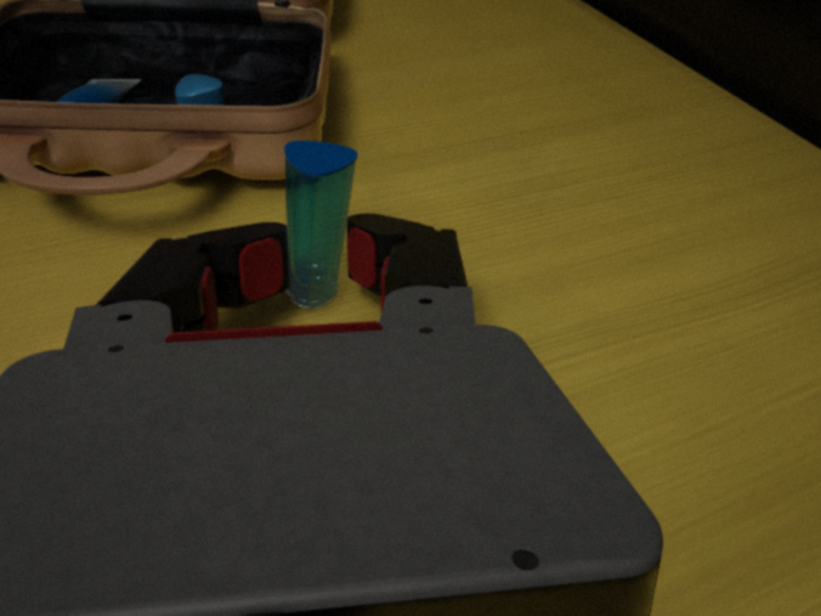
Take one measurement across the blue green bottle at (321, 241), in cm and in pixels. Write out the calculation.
True span ≈ 10.6 cm
Endpoints: (321, 142), (321, 307)
Apparent span = 307 - 142 = 165 px
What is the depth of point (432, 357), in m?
0.202
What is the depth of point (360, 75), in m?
0.637
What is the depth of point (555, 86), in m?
0.637
